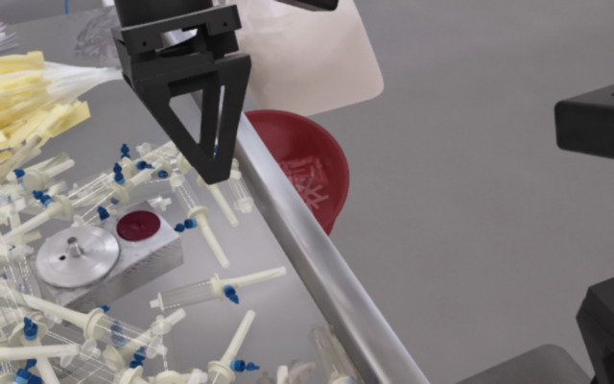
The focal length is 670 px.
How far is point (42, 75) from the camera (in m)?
0.614
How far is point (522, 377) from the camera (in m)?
1.224
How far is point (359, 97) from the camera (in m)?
2.133
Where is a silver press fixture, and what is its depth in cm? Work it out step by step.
Position in the image: (76, 252)
Edges: (92, 224), (125, 295)
Apparent size = √((125 − 92)² + (295 − 224)²) = 78 px
Actual size ≈ 5.6 cm
Distance = focal length × actual size ÷ apparent size = 670 × 5.6 ÷ 78 = 48.1 cm
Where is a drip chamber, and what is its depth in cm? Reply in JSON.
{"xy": [27, 182], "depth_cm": 49.6}
